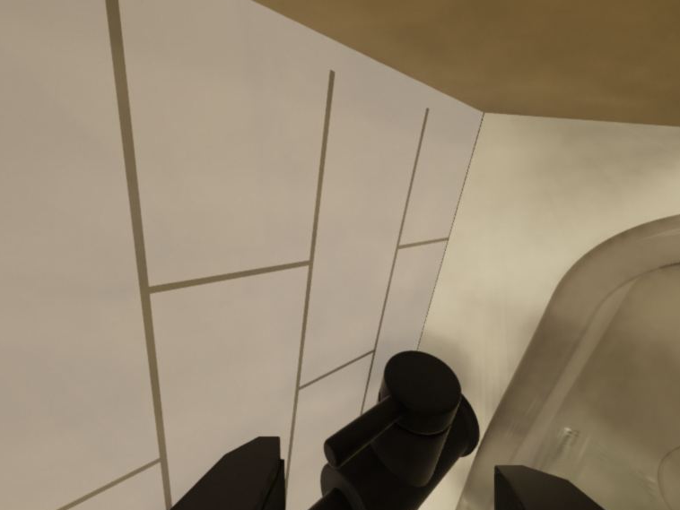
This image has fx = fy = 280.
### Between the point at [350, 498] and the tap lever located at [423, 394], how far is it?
4.3 centimeters.

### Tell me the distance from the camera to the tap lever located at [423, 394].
9.3 centimeters.

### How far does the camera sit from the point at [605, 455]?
13.0 centimeters.

